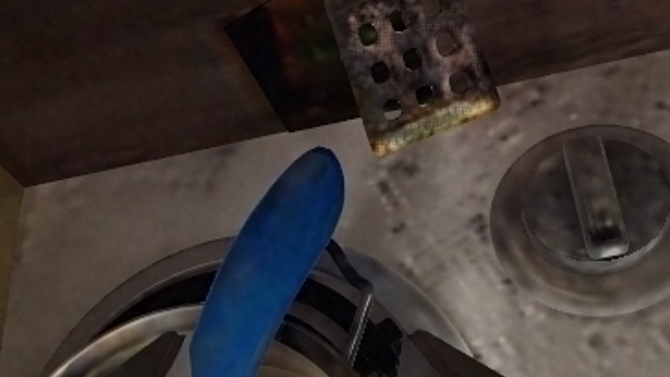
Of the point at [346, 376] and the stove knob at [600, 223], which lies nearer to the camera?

the point at [346, 376]

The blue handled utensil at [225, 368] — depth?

0.209 m

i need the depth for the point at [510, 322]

0.255 m

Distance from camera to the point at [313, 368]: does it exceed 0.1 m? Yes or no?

yes

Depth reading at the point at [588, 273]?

0.249 m

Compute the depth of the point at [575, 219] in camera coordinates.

0.251 m

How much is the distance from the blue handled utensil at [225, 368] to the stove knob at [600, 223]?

0.097 m

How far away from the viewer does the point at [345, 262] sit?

0.225 m

